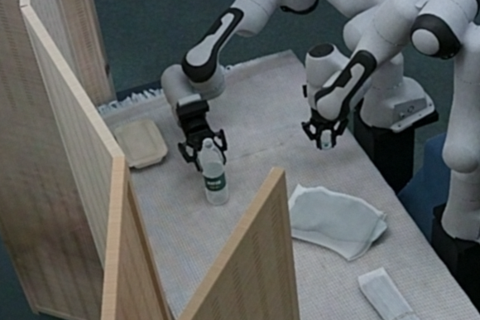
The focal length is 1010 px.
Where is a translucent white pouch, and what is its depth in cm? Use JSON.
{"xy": [355, 225], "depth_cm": 270.2}
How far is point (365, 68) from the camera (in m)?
2.438
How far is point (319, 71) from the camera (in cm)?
261.7
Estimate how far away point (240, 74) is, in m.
3.258
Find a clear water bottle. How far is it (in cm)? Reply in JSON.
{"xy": [210, 164], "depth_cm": 274.7}
